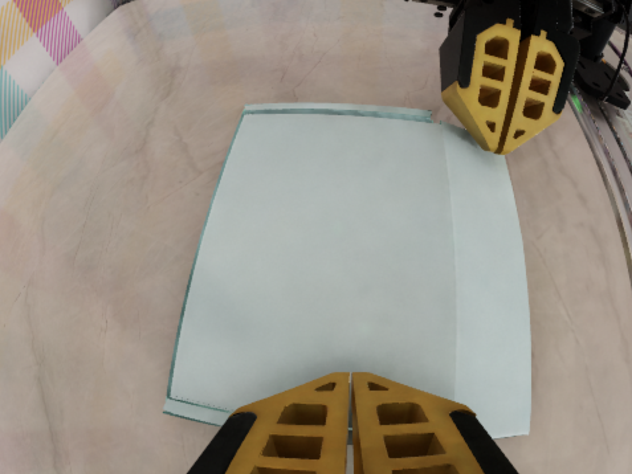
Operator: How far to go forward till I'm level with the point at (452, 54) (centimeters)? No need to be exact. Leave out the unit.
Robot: 8
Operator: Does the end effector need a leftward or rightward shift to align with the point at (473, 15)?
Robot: right
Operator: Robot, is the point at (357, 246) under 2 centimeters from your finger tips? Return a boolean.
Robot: false
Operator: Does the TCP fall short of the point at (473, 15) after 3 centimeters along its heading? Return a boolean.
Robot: true
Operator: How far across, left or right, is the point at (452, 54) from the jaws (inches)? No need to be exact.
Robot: right by 2
